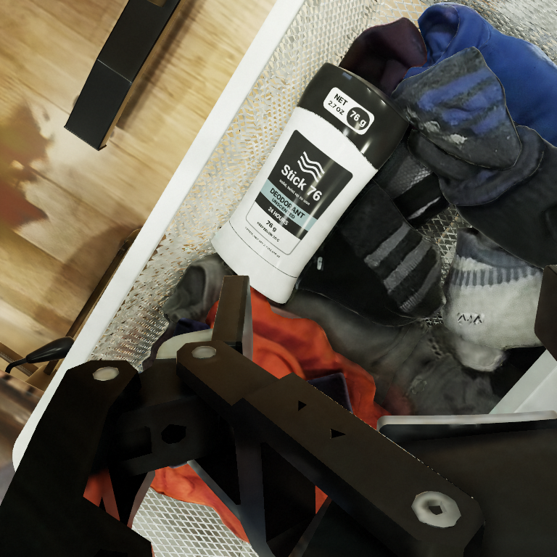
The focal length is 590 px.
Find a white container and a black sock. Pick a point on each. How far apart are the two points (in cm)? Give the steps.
White container: pixel (300, 209), depth ≈ 36.8 cm
Black sock: pixel (355, 283), depth ≈ 38.8 cm
Difference in the image plane ≈ 5.9 cm
Depth difference = 38.8 - 36.8 = 2.0 cm
Total distance = √(difference in the image plane² + depth difference²) = √(5.9² + 2.0²) = 6.2 cm
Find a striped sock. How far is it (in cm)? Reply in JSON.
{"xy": [416, 267], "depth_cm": 37.0}
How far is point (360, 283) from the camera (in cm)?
38.7
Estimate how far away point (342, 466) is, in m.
0.082
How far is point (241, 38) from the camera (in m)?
1.045
